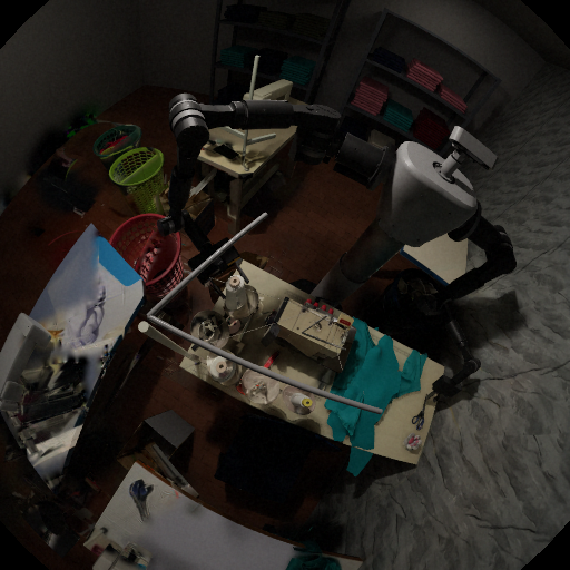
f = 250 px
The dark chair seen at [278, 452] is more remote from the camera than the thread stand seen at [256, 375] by 14.0 in.
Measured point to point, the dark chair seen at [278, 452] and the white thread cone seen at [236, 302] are 36.4 in apart.
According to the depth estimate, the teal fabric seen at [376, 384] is 40.6 in from the camera.
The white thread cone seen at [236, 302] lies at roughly 29.6 in from the camera.
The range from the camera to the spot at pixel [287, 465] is 44.0 in.
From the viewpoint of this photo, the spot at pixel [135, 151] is 63.3 in away.
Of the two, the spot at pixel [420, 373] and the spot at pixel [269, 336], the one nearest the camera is the spot at pixel [269, 336].
